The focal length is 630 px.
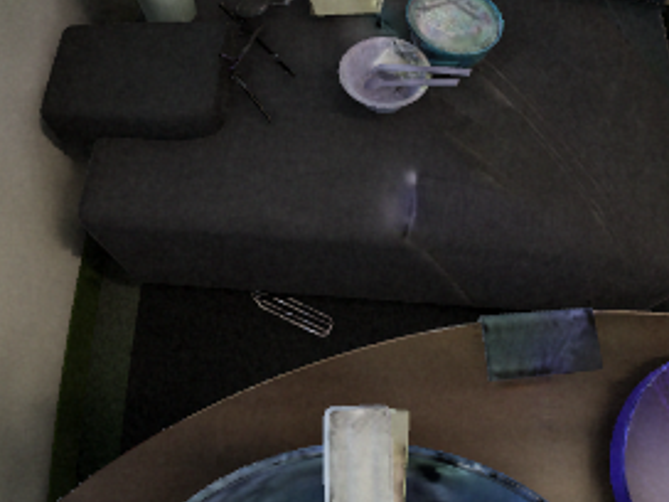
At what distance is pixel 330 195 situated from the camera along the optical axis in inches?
40.59

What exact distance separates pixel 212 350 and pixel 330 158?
1.770 feet

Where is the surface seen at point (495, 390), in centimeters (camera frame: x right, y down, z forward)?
(6.5, 5.6, 24.5)

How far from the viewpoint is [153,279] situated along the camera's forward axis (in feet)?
4.282

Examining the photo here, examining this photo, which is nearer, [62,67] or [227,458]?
[227,458]

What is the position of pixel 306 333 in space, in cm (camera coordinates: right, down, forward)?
(-6.2, 17.8, 135.8)

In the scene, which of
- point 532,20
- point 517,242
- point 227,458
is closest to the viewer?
point 227,458

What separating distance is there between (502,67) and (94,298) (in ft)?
3.296

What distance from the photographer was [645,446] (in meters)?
0.230

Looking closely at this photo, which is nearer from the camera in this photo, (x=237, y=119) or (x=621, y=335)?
(x=621, y=335)

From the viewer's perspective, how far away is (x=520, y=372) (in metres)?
0.246

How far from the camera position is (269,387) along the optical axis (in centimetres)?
25.1

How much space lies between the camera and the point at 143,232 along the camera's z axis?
106.1 centimetres

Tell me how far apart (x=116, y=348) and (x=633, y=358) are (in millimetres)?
1290

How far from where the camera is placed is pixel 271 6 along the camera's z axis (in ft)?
3.777

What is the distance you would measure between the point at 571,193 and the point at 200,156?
0.635 meters

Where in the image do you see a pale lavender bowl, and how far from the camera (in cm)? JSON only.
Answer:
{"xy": [350, 79], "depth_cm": 106.4}

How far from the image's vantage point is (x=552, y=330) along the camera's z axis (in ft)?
0.826
